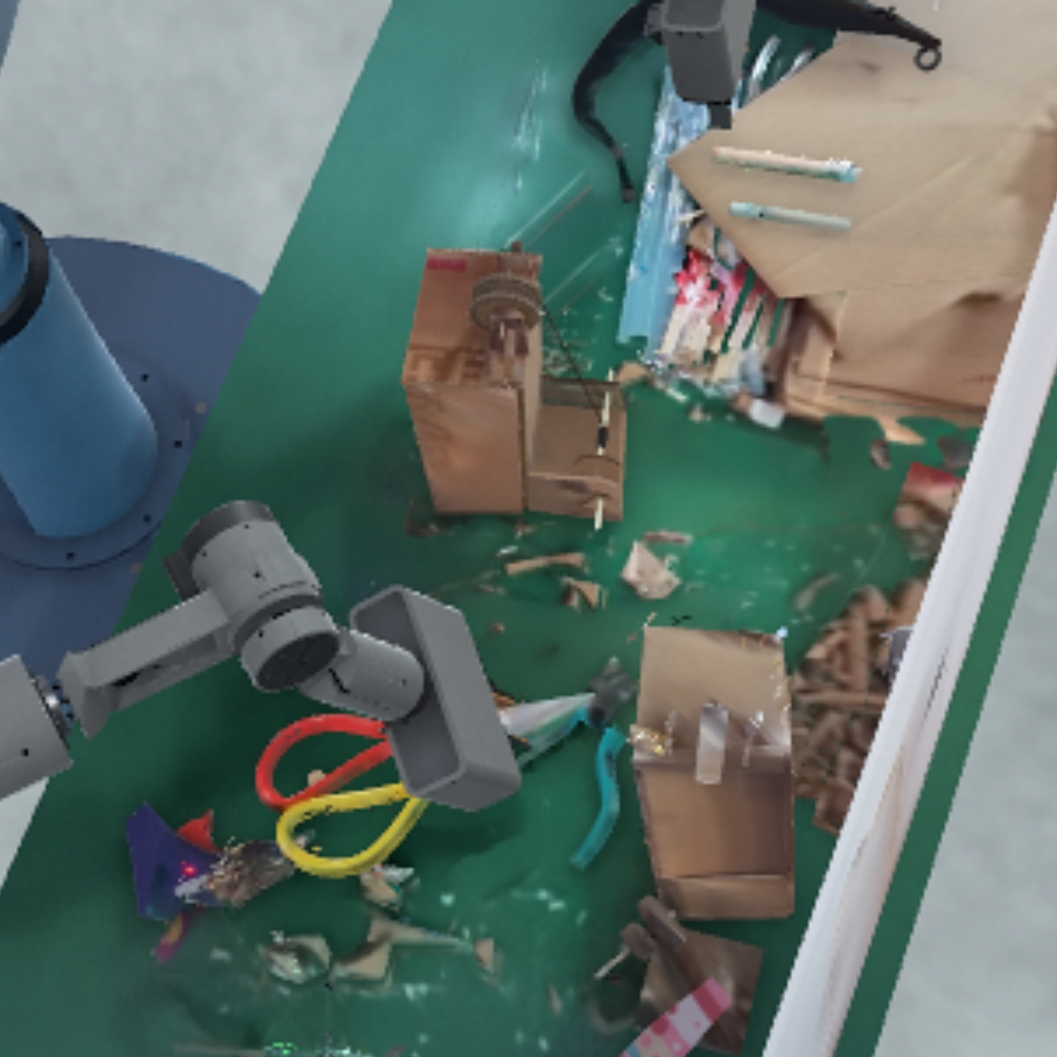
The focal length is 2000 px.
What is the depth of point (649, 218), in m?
1.626
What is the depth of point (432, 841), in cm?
147.3
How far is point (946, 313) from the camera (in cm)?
157.1
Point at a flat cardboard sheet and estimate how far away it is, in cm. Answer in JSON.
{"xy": [981, 208], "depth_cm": 159.4}
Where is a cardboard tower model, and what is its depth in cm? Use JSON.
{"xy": [537, 428], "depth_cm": 155.6}
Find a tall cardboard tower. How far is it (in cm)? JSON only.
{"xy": [729, 698], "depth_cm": 116.7}
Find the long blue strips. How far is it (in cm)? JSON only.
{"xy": [645, 309], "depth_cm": 160.0}
